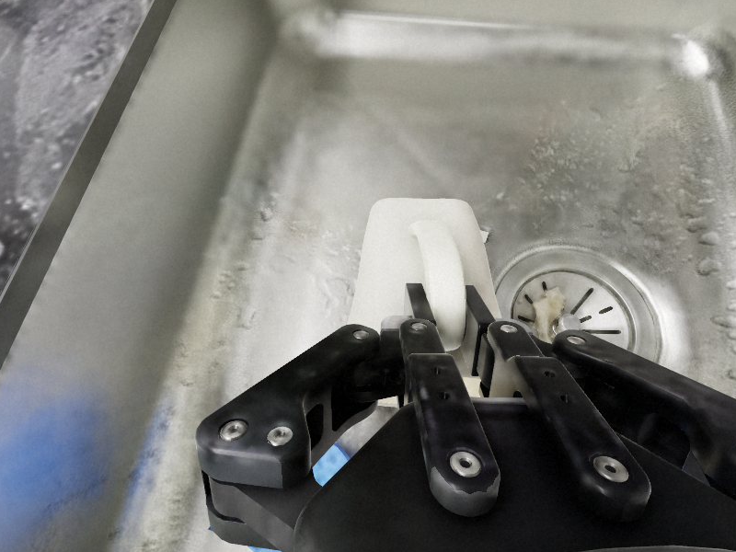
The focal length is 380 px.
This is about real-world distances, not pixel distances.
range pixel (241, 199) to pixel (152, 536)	223 millimetres
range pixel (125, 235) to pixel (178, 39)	117 millimetres
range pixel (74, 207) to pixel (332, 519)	168 millimetres
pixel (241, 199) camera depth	294 millimetres
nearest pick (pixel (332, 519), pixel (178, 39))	pixel (332, 519)
